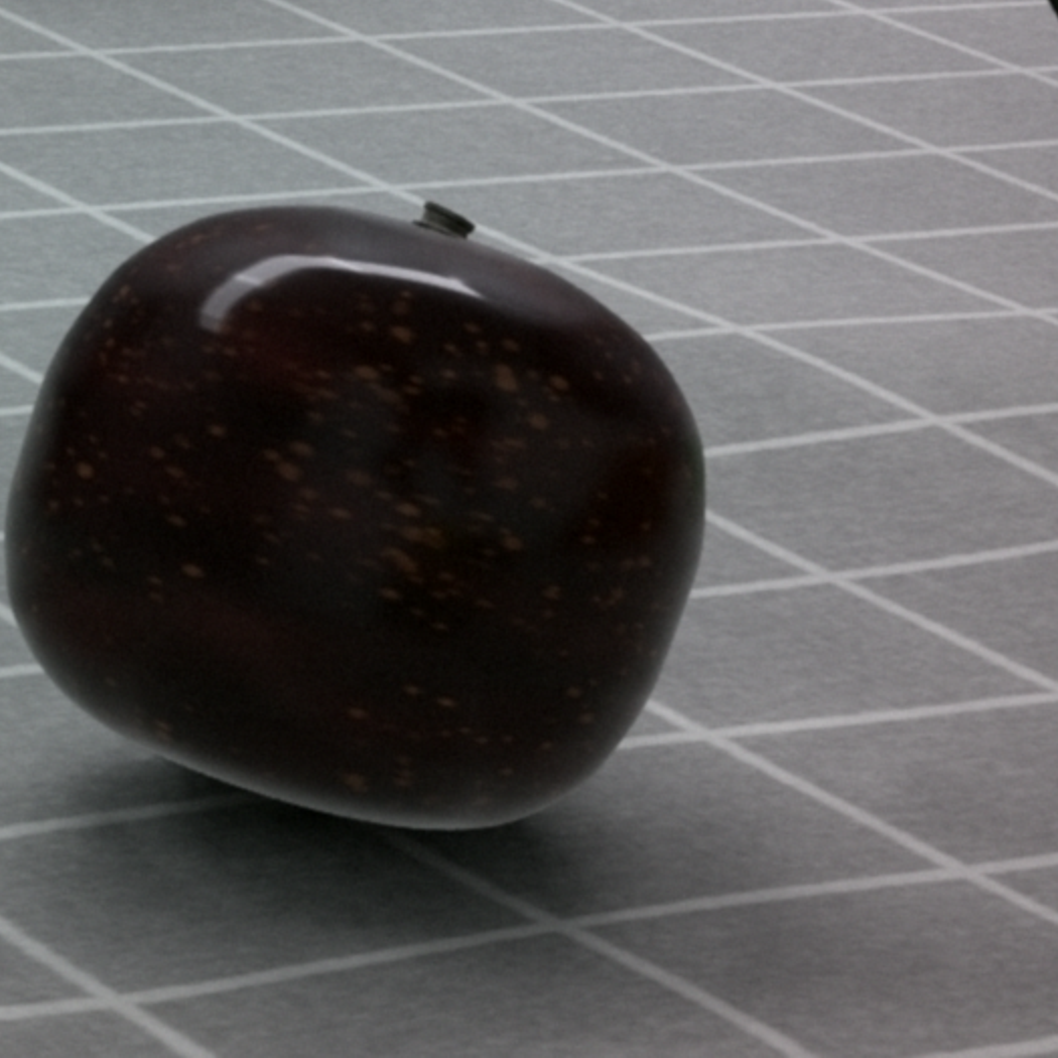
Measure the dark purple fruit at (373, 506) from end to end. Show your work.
Actual size ≈ 6.1 cm
Edge pixels: (38, 395), (684, 610)
Size in the image = √((684 - 38)² + (610 - 395)²) = 681 px
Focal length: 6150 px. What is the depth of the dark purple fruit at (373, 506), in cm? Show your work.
Distance from the camera = focal length · actual size / size in the image = 6150 · 6.1 / 681 = 55.1 cm
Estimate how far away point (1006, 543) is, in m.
0.676
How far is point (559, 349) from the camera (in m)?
0.543
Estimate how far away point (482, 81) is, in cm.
87.2
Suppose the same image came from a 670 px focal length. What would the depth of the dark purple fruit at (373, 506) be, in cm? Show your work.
Distance from the camera = focal length · actual size / size in the image = 670 · 6.1 / 681 = 6.0 cm
